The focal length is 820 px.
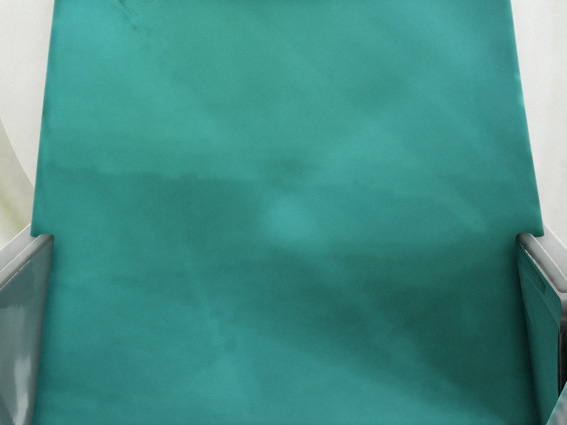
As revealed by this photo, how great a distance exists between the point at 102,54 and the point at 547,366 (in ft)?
0.254

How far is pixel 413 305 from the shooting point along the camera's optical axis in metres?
0.109

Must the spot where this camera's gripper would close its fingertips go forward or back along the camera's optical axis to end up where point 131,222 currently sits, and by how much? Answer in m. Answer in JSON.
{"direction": "back", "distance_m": 0.021}

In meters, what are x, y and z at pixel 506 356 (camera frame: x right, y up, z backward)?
(0.029, -0.019, -0.107)

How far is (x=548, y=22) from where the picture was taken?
0.171 meters

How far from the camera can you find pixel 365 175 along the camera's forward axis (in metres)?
0.116

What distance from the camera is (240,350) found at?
108mm

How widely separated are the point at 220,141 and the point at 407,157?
2.7cm

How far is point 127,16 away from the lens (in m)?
0.127

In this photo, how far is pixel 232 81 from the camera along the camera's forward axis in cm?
12.2

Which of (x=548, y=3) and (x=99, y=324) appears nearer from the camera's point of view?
(x=99, y=324)

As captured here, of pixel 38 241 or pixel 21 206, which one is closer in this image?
pixel 38 241

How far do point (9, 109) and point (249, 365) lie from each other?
10.1 centimetres

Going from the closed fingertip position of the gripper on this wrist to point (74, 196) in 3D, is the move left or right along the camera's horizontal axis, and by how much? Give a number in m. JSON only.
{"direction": "left", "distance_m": 0.030}

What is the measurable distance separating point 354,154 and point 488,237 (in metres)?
0.022

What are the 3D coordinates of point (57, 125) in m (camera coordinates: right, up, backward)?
(-0.033, 0.013, -0.121)

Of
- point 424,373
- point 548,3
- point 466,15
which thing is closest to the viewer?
point 424,373

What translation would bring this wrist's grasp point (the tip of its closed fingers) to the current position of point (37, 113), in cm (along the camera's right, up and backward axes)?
(-5.5, 3.1, -4.5)

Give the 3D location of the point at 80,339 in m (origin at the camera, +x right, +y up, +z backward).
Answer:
(-0.027, -0.017, -0.109)

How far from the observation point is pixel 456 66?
12.3cm

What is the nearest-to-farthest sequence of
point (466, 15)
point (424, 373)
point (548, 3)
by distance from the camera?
point (424, 373) < point (466, 15) < point (548, 3)

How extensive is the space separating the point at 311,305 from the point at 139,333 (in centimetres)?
2.3

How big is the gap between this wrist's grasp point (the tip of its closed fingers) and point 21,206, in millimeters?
82

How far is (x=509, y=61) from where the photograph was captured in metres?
0.123

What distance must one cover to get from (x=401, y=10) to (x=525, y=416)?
63mm

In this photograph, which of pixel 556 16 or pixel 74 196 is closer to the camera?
pixel 74 196

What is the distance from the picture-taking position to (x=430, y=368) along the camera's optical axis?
0.349 ft
